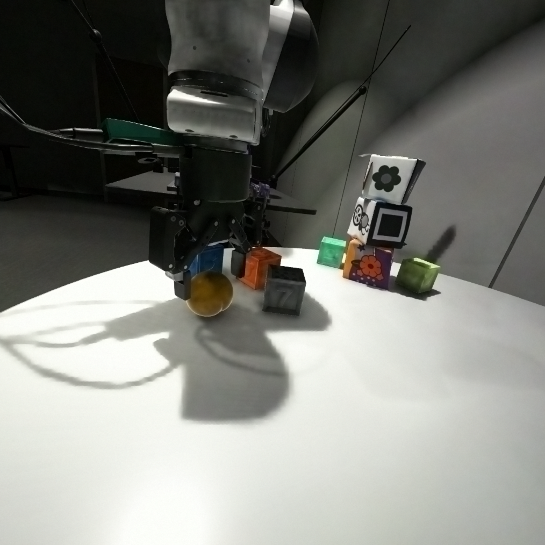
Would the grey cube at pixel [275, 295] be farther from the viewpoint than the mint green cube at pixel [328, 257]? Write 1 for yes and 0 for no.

0

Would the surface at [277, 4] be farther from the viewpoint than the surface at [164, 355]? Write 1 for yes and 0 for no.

1

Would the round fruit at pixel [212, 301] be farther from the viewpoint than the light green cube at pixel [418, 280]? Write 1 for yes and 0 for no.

0

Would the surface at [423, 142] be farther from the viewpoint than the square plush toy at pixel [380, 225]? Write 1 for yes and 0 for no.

1

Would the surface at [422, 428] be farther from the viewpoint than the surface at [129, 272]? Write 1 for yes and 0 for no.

0

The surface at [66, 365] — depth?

The surface at [66, 365] lies at roughly 23.6 centimetres from the camera.

